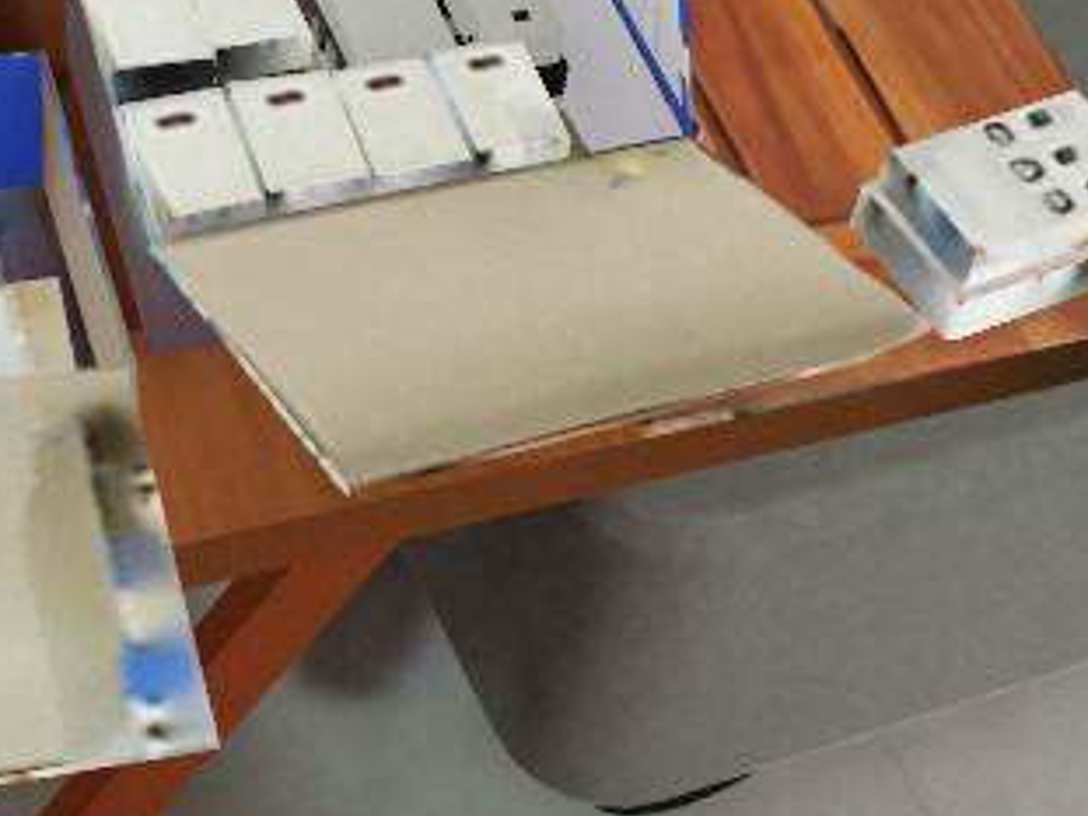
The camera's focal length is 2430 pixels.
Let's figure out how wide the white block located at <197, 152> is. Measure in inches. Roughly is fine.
1 in

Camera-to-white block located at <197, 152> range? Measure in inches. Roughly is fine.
22 in

